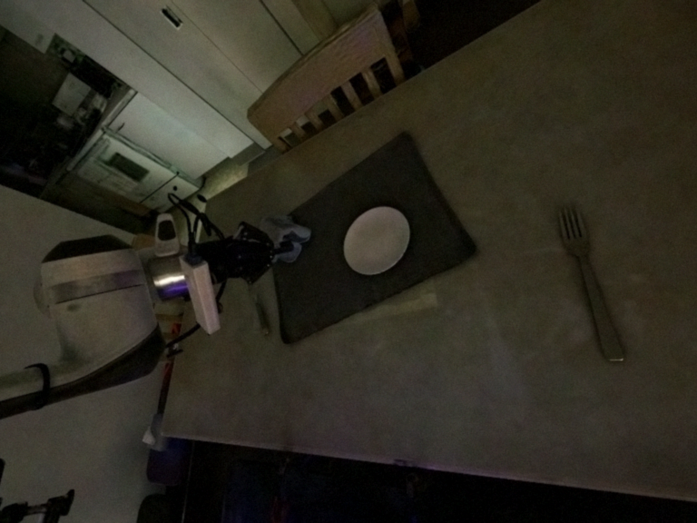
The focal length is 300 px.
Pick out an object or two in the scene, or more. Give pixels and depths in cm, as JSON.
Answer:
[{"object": "white plate", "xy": [380, 240], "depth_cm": 57.0}, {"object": "wooden chair", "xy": [346, 44], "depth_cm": 70.7}, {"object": "metal utensil", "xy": [581, 249], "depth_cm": 40.5}]

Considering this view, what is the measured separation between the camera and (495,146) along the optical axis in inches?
20.57

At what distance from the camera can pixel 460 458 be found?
1.311 feet

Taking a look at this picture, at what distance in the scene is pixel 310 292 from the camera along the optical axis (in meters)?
0.64

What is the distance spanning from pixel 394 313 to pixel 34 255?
5.335 feet

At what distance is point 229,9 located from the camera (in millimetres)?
1553

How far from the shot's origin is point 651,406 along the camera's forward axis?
1.079ft

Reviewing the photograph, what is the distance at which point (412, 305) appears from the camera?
0.51 m

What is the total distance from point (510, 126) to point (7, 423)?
72.90 inches

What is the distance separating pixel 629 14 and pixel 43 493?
2141mm

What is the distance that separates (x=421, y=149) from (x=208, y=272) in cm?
46.8

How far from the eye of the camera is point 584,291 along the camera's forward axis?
391mm

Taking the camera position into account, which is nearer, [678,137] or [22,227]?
[678,137]

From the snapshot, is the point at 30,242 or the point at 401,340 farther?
the point at 30,242

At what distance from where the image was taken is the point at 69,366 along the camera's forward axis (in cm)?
28.3

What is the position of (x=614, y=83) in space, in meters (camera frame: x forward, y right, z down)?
(0.456, 0.386, -0.260)

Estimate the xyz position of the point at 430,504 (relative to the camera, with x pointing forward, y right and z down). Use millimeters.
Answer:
(421, 112, 340)

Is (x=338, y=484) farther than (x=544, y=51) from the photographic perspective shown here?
No
